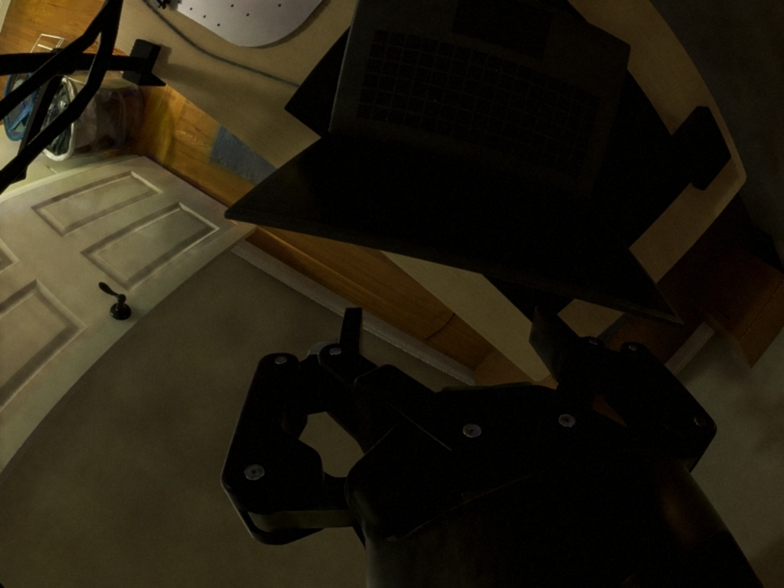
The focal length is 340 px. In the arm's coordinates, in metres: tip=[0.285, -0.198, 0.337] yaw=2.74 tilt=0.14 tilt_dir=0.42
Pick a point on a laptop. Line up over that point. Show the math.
Laptop: at (459, 57)
Where the gripper would land: (429, 202)
Gap right in the image ~ 0.029 m
Gap up in the image ~ 0.181 m
Image right, in the arm's axes = (cos(yaw), sin(yaw)) = (cos(2.74), sin(2.74)) = (-0.920, 0.391)
Image up, in the arm's axes = (-sin(yaw), cos(yaw)) = (-0.391, -0.920)
Move = gap right * image right + gap up * image up = 0.029 * (-0.920, 0.391) + 0.181 * (-0.391, -0.920) = (-0.097, -0.155) m
Target = tip + move = (0.285, -0.198) + (-0.097, -0.155) = (0.188, -0.353) m
Length of the move = sqrt((-0.097)**2 + (-0.155)**2) = 0.183 m
Lined up before moving (within 0.02 m)? 0.183 >= 0.02, so no
